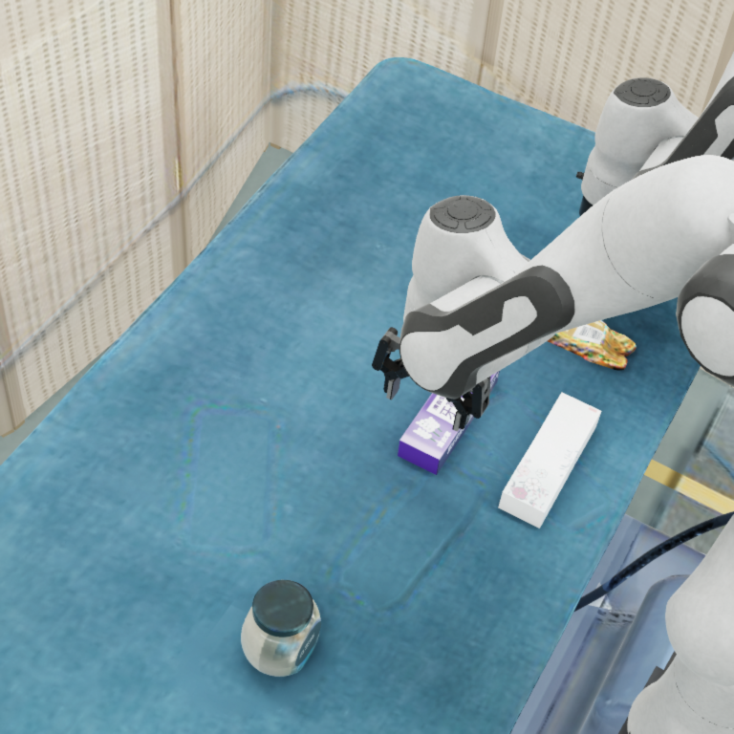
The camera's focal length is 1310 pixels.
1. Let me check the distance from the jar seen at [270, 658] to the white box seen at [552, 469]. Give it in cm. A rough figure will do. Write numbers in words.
Forty-five centimetres
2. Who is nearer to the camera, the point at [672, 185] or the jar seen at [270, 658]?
The point at [672, 185]
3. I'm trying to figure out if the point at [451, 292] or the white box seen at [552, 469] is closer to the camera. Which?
The point at [451, 292]
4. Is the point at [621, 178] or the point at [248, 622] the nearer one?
The point at [248, 622]
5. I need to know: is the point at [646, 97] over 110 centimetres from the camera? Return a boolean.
True
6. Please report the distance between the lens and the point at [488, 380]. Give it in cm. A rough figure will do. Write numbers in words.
One hundred fifty-three centimetres
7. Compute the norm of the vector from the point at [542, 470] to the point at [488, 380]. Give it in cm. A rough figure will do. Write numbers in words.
Twenty centimetres
